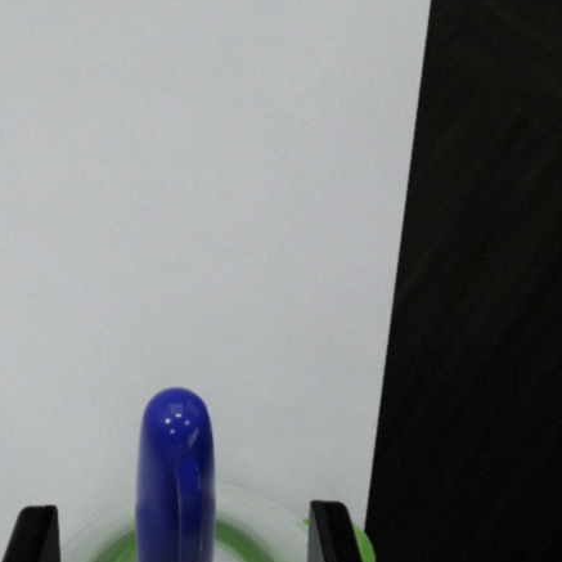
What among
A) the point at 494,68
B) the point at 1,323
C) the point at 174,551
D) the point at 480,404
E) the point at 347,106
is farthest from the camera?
the point at 494,68

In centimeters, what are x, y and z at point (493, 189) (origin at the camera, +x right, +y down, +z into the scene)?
(25.3, -11.1, 99.1)

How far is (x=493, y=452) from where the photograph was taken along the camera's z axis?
3.074 feet

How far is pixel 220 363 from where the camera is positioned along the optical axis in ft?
0.892

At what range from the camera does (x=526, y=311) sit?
969 millimetres

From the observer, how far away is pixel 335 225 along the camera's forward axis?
28.4 cm

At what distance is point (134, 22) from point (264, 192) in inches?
3.18

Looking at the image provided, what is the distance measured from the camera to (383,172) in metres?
0.290

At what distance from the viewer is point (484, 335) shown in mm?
959

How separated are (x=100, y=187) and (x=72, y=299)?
0.041 meters

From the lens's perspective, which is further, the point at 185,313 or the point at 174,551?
the point at 185,313

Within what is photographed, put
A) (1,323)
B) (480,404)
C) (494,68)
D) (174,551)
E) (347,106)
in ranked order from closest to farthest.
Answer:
(174,551) < (1,323) < (347,106) < (480,404) < (494,68)

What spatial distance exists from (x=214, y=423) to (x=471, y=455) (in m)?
0.719

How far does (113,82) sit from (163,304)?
83 millimetres

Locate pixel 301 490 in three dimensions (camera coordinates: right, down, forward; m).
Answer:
(0.006, 0.067, 0.268)

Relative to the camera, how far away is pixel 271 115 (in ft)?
0.948

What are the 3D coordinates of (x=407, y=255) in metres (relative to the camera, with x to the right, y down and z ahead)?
(0.147, -0.031, 0.965)

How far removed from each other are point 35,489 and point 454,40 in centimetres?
89.7

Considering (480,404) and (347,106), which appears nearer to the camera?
(347,106)

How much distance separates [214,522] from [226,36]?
182 millimetres

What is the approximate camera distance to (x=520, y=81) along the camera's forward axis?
101.9 centimetres

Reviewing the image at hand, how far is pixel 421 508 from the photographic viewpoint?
0.917 m

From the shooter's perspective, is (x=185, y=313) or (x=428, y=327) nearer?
(x=185, y=313)
